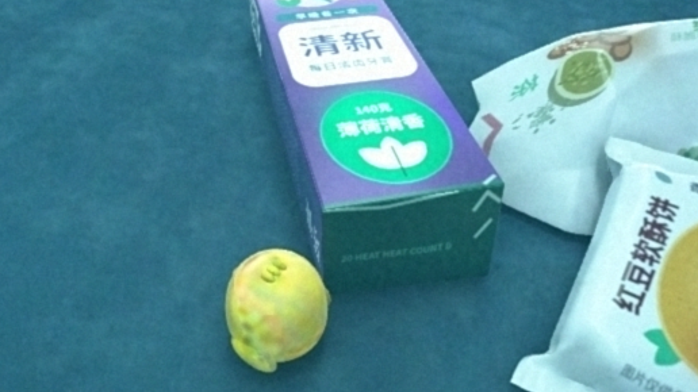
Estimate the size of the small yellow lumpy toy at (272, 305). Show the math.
Actual span ≈ 3.1 cm
Edges: (247, 259), (300, 355)
Span in pixels = √((300 − 247)² + (355 − 259)²) = 110 px
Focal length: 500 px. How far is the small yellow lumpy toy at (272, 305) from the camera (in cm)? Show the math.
Distance from the camera = focal length × actual span / span in pixels = 500 × 3.1 / 110 = 14.1 cm
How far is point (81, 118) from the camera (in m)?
0.232
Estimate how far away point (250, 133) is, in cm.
22.4
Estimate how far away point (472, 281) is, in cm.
17.1
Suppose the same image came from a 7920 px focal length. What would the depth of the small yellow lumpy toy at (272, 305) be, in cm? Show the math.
Distance from the camera = focal length × actual span / span in pixels = 7920 × 3.1 / 110 = 223.2 cm
